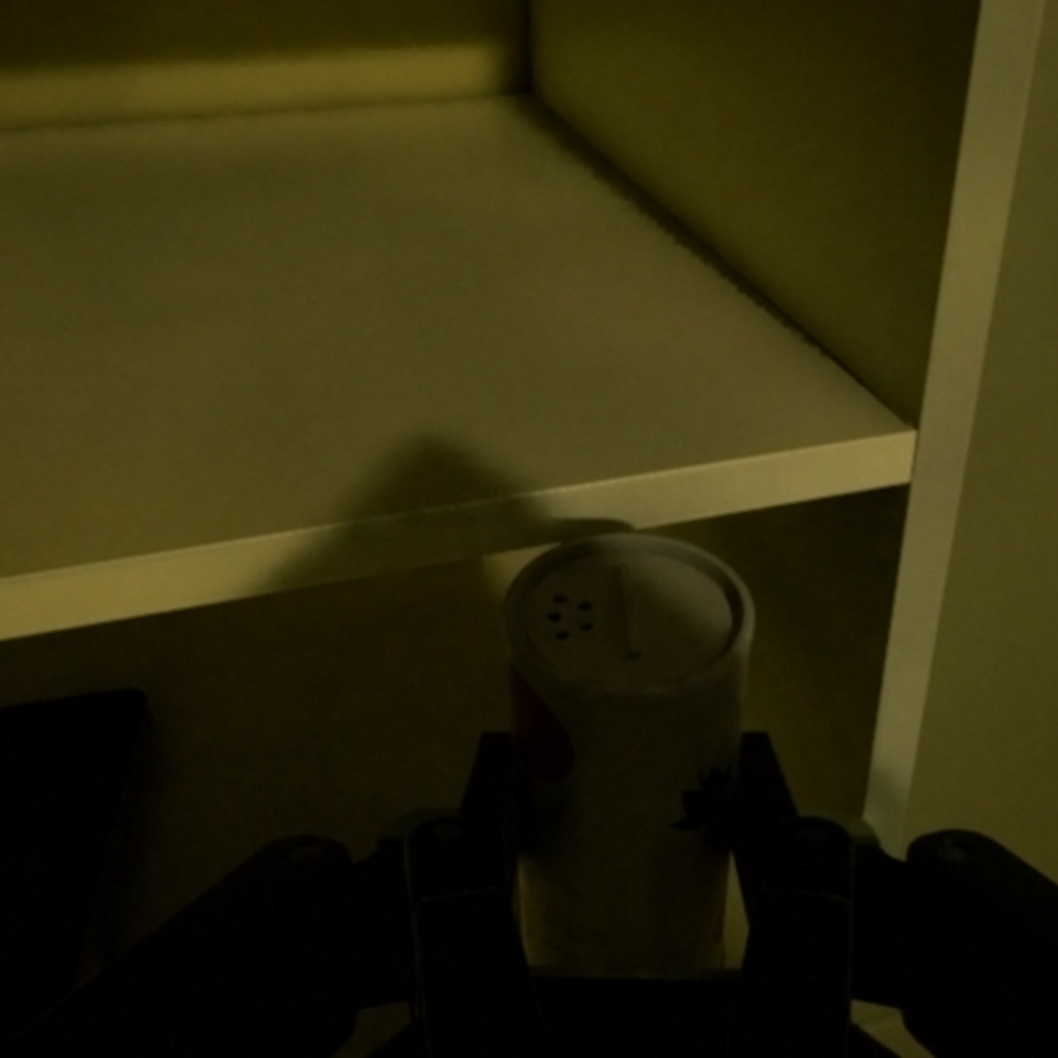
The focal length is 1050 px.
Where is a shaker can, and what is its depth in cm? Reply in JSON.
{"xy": [596, 849], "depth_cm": 17.0}
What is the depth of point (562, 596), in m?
0.176
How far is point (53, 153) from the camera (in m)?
0.455
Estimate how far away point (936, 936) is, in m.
0.141
